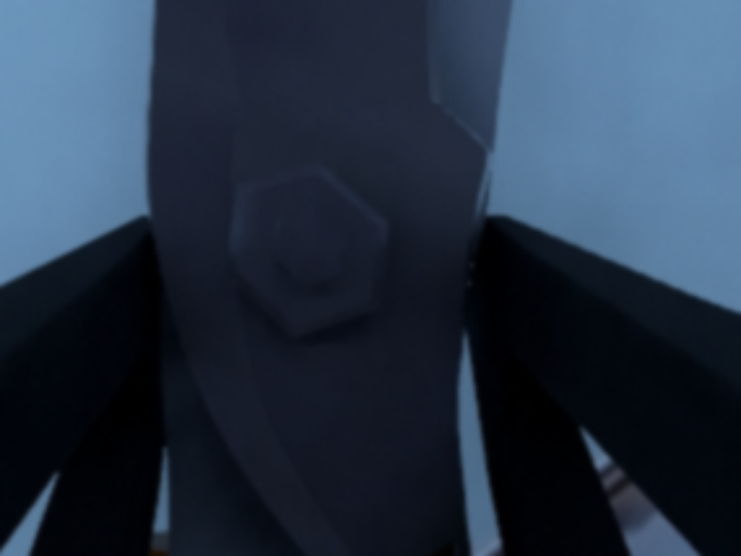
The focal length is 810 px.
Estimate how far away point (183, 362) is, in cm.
7.4
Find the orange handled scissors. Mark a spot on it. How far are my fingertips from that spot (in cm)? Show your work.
Where the fingertips would meet: pixel (322, 268), depth ≈ 8.5 cm
Orange handled scissors: pixel (258, 175), depth ≈ 6.9 cm
Ahead = object depth - fingertip depth = 6.9 - 8.5 = -1.6 cm
Right of the fingertips ≈ -0.6 cm
Down from the fingertips ≈ -1.0 cm
Straight-line distance = sqrt(ahead^2 + right^2 + down^2) = sqrt((-1.6)^2 + (-0.6)^2 + (-1.0)^2) = 2.0 cm
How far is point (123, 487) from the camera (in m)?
0.067
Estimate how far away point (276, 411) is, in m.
0.066
